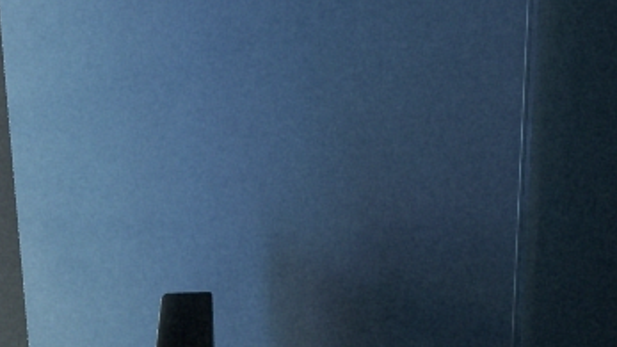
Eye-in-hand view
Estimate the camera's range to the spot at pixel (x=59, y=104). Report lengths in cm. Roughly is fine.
25 centimetres

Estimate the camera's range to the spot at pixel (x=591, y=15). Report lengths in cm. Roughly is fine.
11 centimetres

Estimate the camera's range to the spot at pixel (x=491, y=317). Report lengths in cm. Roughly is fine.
12 centimetres

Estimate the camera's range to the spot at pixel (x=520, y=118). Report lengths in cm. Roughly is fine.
11 centimetres

